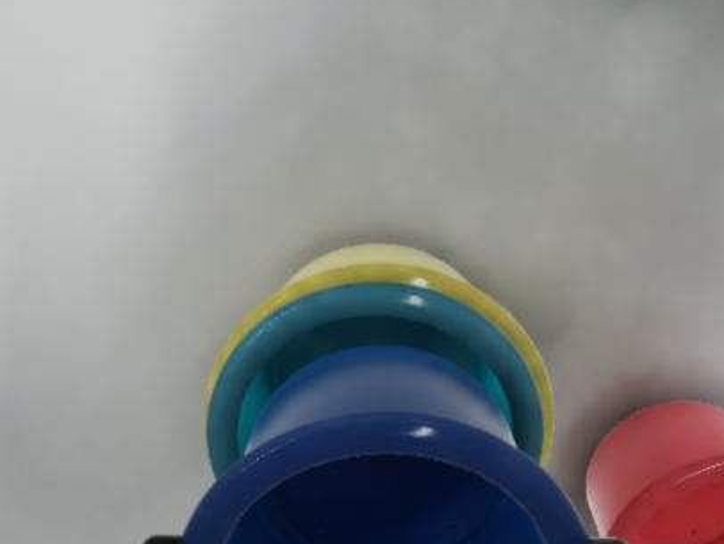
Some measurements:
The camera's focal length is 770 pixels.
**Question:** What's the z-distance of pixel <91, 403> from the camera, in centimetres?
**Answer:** about 24.2 cm

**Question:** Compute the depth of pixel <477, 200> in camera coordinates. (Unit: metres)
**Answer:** about 0.218 m

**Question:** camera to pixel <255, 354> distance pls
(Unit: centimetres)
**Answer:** about 17.8 cm

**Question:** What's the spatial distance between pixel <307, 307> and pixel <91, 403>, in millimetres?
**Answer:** about 104 mm

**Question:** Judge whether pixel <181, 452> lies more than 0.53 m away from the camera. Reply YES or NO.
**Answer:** NO

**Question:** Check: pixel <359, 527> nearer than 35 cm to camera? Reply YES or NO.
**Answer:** YES

